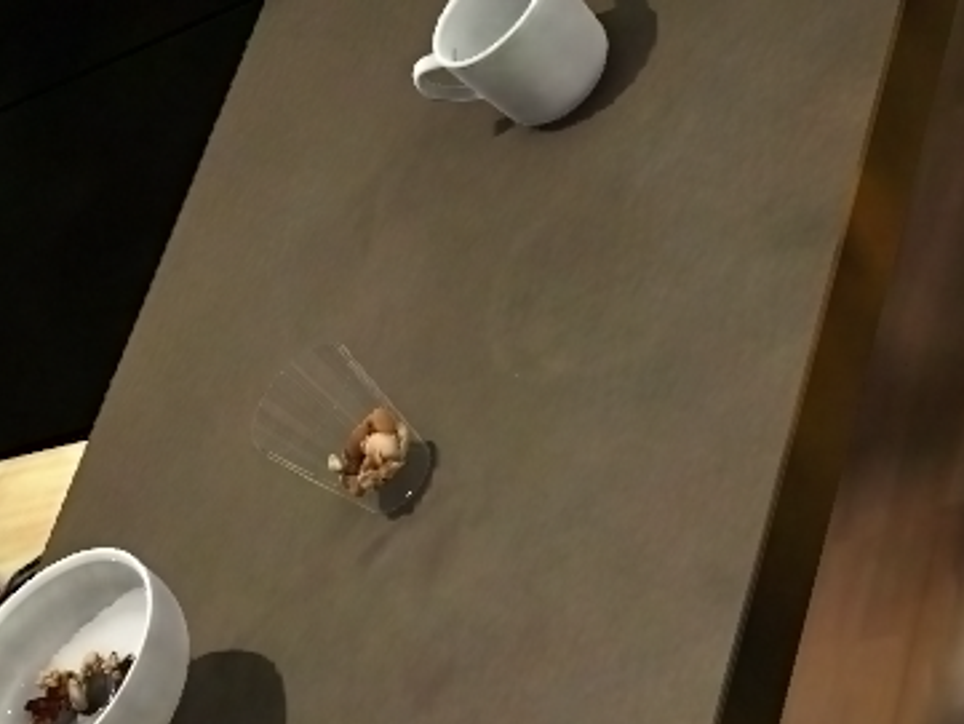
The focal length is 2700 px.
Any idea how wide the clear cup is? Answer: 0.06 m
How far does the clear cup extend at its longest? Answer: 0.10 m
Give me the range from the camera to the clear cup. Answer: 1.47 m
